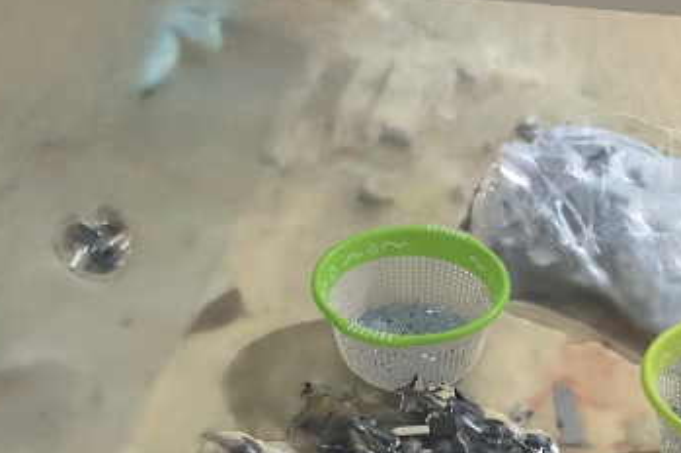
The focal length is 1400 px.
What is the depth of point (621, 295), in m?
1.178
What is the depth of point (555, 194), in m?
1.305
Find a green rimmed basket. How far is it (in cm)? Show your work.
Location: (422, 241)
Endpoints: (324, 315), (508, 296)
Apparent size = sqrt((508 - 324)^2 + (315 - 296)^2) = 185 px
Actual size: about 14.6 cm
Distance from the camera = focal length * actual size / apparent size = 1400 * 14.6 / 185 = 110.5 cm
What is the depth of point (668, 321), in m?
1.175
